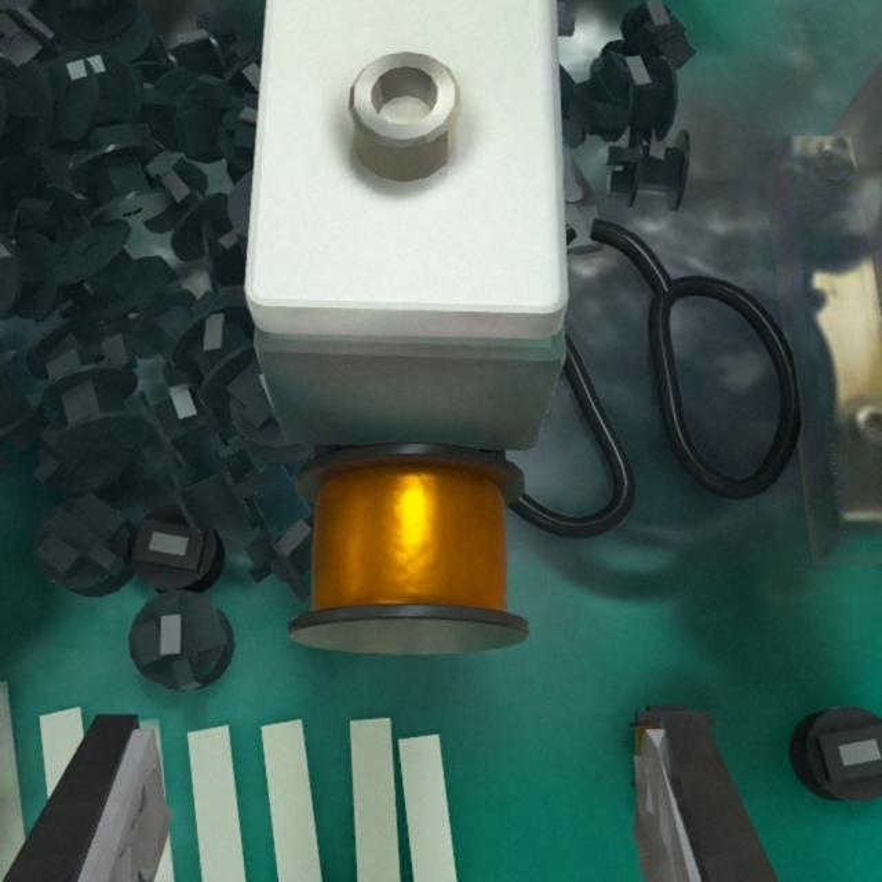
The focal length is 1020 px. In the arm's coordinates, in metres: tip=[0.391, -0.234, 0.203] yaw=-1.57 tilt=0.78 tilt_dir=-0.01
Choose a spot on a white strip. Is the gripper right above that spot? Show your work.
White strip: pixel (302, 853)
Where the gripper would land: (419, 790)
Gap right in the image ≈ -0.037 m
Gap up in the image ≈ -0.019 m
Image right, in the arm's axes = (cos(yaw), sin(yaw)) = (cos(-1.57), sin(-1.57)) = (0.001, -1.000)
Image up, in the arm's axes = (-sin(yaw), cos(yaw)) = (1.000, 0.001)
Move = gap right * image right + gap up * image up = -0.037 * (0.001, -1.000) + (-0.019) * (1.000, 0.001) = (-0.019, 0.037) m
New position = tip + move = (0.391, -0.234) + (-0.019, 0.037) = (0.372, -0.197) m
Distance to move = sqrt((-0.019)^2 + 0.037^2) = 0.042 m
Lined up (within 0.02 m)? 0.042 >= 0.02, so no
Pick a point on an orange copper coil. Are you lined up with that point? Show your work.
Orange copper coil: pixel (375, 590)
Where the gripper would land: (419, 790)
Gap right in the image ≈ -0.003 m
Gap up in the image ≈ 0.019 m
Image right, in the arm's axes = (cos(yaw), sin(yaw)) = (cos(-1.57), sin(-1.57)) = (0.001, -1.000)
Image up, in the arm's axes = (-sin(yaw), cos(yaw)) = (1.000, 0.001)
Move = gap right * image right + gap up * image up = -0.003 * (0.001, -1.000) + 0.019 * (1.000, 0.001) = (0.019, 0.003) m
New position = tip + move = (0.391, -0.234) + (0.019, 0.003) = (0.410, -0.231) m
Distance to move = sqrt(0.019^2 + 0.003^2) = 0.019 m
Lined up (within 0.02 m)? 0.019 < 0.02, so yes
